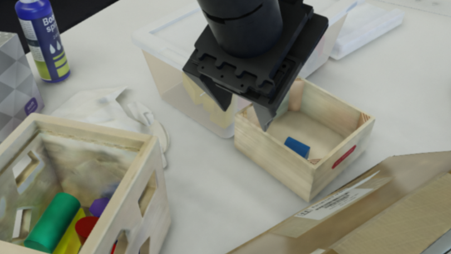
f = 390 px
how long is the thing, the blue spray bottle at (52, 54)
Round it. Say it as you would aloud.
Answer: Fourteen centimetres
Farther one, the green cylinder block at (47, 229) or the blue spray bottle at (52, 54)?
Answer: The blue spray bottle
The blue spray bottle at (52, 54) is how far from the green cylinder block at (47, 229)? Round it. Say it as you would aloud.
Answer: Thirty-four centimetres
